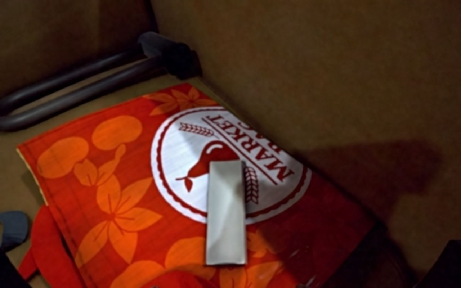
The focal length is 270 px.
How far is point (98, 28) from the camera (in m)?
0.41
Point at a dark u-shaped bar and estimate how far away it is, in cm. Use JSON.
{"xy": [166, 50], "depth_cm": 36.1}
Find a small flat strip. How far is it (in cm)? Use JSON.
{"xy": [222, 181], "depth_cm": 24.3}
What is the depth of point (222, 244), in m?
0.21
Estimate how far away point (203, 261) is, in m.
0.21
